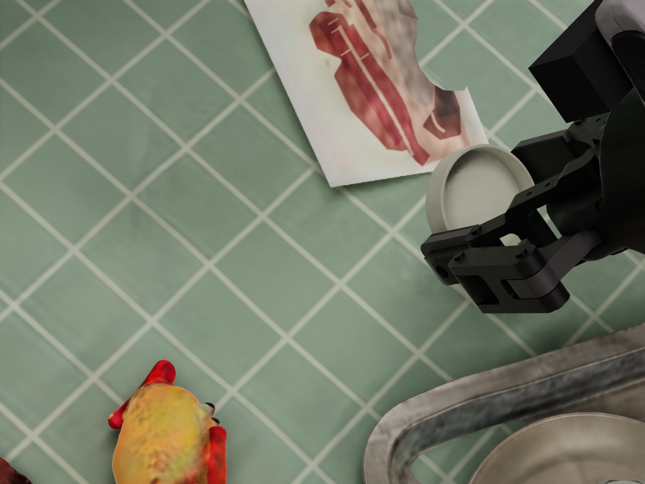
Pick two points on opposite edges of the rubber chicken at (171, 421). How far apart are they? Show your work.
Real span ≈ 4.7 cm
Opposite edges: (107, 421), (219, 421)
Span in the image = 219 - 107 = 112 px
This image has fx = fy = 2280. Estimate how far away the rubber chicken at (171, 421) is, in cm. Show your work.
Distance = focal length · real span / span in the image = 2280 · 4.7 / 112 = 95.7 cm
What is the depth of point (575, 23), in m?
0.829
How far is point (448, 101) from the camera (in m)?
1.086
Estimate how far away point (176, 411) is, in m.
0.937
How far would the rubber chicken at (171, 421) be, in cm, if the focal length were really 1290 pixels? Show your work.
Distance = focal length · real span / span in the image = 1290 · 4.7 / 112 = 54.1 cm
